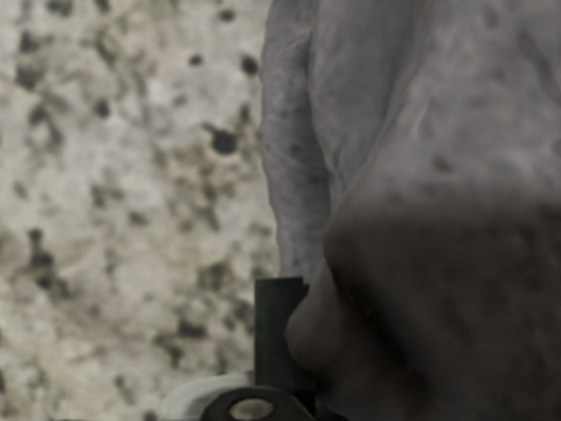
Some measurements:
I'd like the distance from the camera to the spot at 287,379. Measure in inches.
5.0 in
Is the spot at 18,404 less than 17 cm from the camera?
no
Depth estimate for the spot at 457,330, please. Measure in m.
0.135 m
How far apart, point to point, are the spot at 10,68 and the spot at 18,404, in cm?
7.2 cm
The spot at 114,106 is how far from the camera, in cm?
20.1 cm
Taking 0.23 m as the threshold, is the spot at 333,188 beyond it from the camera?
no
